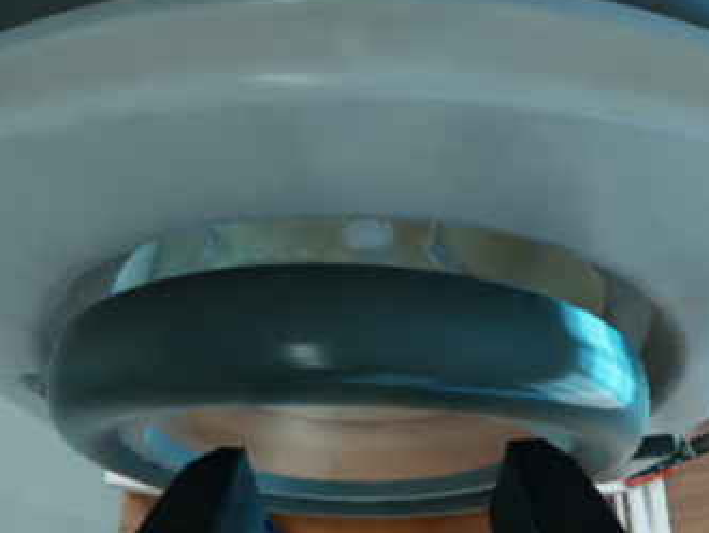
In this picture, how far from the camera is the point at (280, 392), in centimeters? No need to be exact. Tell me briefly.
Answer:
Looks like 9 centimetres.
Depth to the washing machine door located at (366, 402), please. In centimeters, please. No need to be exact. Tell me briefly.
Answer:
10 centimetres or so.
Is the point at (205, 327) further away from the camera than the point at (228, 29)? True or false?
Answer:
true
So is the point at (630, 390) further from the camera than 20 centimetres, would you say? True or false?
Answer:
false
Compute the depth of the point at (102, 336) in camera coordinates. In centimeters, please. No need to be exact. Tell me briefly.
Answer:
Estimated at 10 centimetres.
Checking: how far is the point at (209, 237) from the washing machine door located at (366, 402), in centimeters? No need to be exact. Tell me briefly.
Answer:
The distance is about 19 centimetres.
